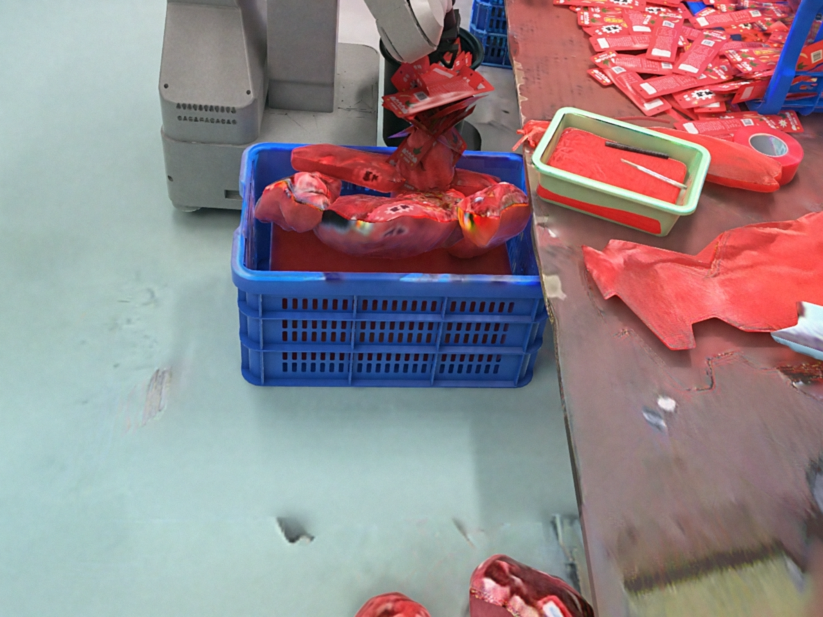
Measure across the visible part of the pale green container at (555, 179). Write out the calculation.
Physical size ≈ 32.1 cm
Edges: (536, 146), (699, 196)
Size in the image = sqrt((699 - 536)^2 + (196 - 146)^2) = 170 px
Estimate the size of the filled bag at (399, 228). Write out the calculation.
Physical size ≈ 25.7 cm
Edges: (321, 221), (450, 234)
Size in the image = sqrt((450 - 321)^2 + (234 - 221)^2) = 130 px
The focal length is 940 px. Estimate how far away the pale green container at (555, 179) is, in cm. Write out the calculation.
Depth = focal length * physical size / size in the image = 940 * 32.1 / 170 = 177.5 cm
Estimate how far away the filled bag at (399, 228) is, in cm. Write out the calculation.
Depth = focal length * physical size / size in the image = 940 * 25.7 / 130 = 185.8 cm
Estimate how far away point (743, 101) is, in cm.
212.8
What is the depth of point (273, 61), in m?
2.170
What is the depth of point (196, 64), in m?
2.094
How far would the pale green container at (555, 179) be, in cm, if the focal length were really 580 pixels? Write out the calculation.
Depth = focal length * physical size / size in the image = 580 * 32.1 / 170 = 109.5 cm
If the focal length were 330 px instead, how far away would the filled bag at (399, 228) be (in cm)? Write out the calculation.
Depth = focal length * physical size / size in the image = 330 * 25.7 / 130 = 65.2 cm
